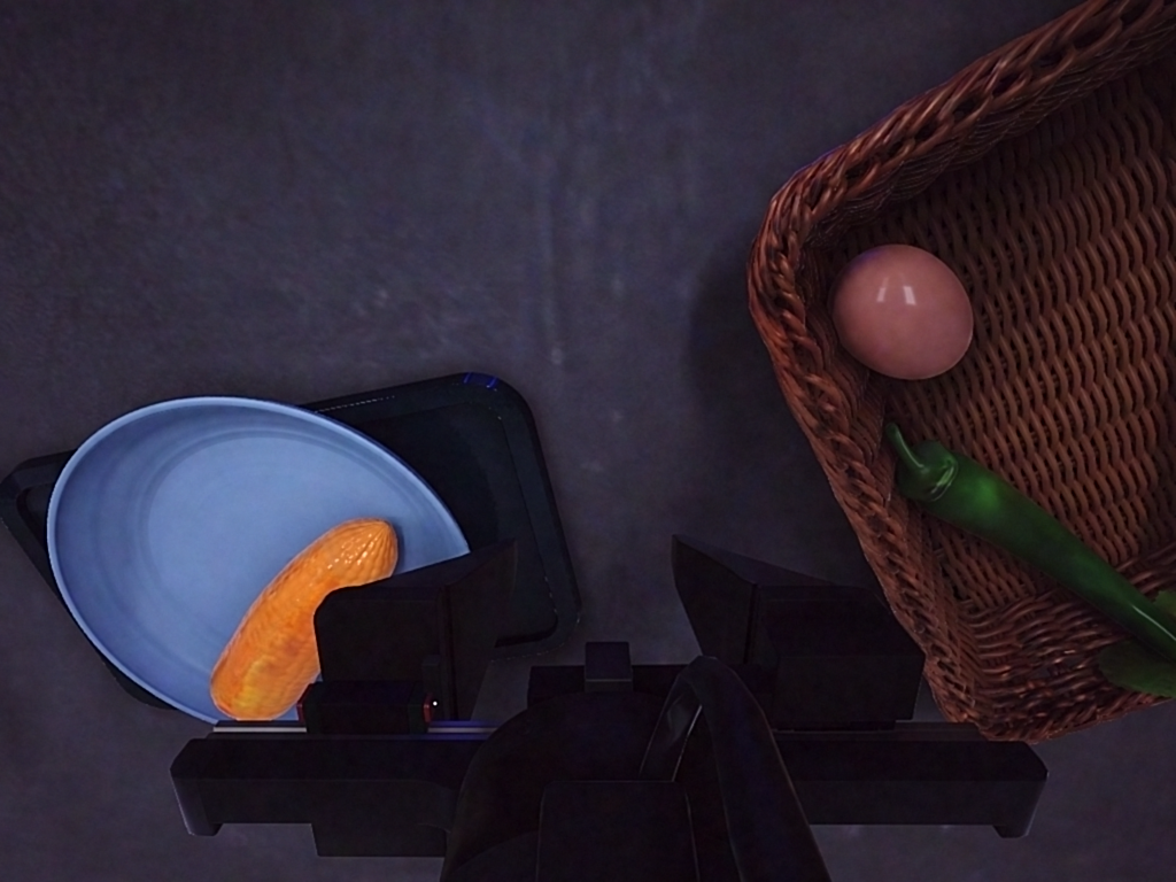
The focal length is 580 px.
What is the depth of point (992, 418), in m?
0.258
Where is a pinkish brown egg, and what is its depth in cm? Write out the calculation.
Location: (915, 318)
Opposite edges: (850, 260), (954, 365)
Span in pixels = √((954 - 850)² + (365 - 260)²) = 148 px
Real span ≈ 5.3 cm
Depth = focal length · real span / span in pixels = 580 · 5.3 / 148 = 20.8 cm
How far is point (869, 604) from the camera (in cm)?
12.4
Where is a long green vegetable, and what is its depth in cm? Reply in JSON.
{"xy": [969, 487], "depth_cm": 23.7}
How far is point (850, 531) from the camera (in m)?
0.301
